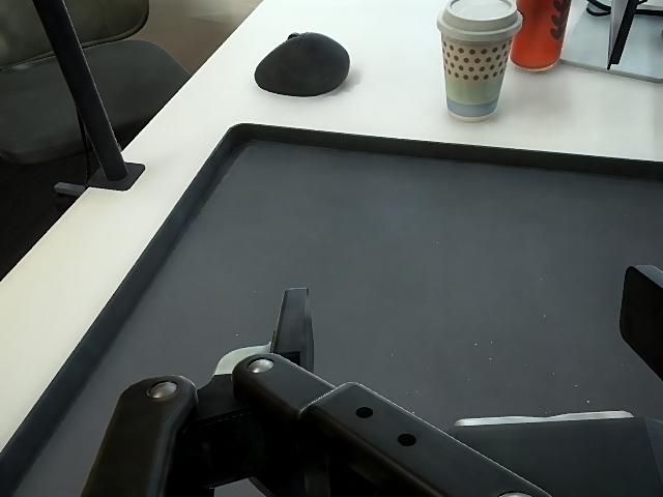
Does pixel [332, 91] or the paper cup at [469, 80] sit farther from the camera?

pixel [332, 91]

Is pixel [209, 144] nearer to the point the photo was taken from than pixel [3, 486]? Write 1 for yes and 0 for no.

0

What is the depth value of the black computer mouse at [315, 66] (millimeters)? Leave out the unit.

724

